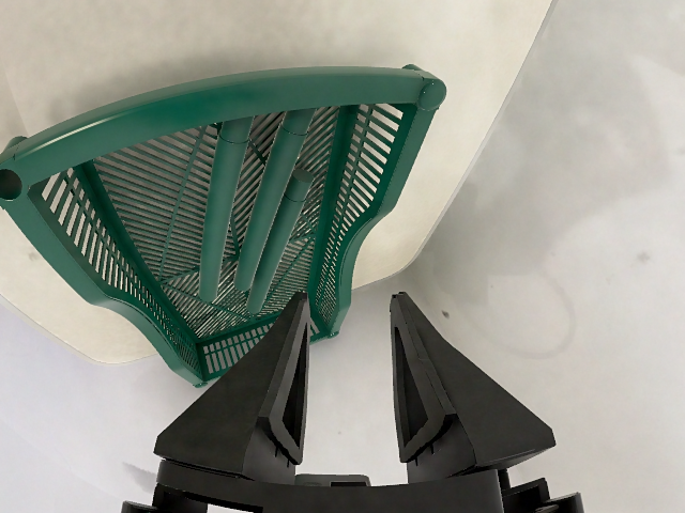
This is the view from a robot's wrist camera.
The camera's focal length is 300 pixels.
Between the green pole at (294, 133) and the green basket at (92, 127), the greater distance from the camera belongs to the green pole.
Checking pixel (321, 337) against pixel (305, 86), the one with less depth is pixel (305, 86).
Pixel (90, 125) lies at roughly 7.6 cm from the camera.
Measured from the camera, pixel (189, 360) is 33.5 cm away.
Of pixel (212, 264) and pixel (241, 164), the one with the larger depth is pixel (212, 264).
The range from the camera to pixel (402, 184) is 21.4 cm.
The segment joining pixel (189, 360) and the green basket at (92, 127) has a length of 33.3 cm.
